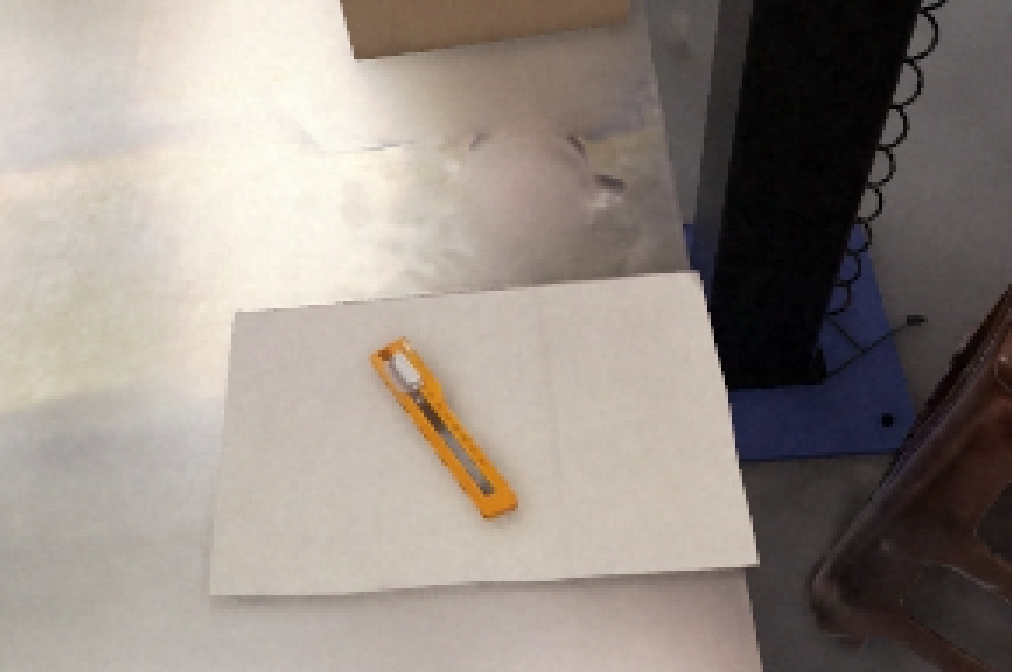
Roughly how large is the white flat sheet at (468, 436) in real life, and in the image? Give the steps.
Real size ≈ 36.4 cm
Opposite edges: (221, 454), (731, 418)
Apparent size = √((731 - 221)² + (454 - 418)²) = 511 px
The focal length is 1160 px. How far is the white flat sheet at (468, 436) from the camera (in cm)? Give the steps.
Depth = focal length · real size / apparent size = 1160 · 36.4 / 511 = 82.6 cm
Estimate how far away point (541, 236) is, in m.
0.92
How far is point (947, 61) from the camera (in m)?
2.05
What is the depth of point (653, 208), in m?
0.93
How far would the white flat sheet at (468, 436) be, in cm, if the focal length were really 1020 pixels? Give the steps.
Depth = focal length · real size / apparent size = 1020 · 36.4 / 511 = 72.7 cm
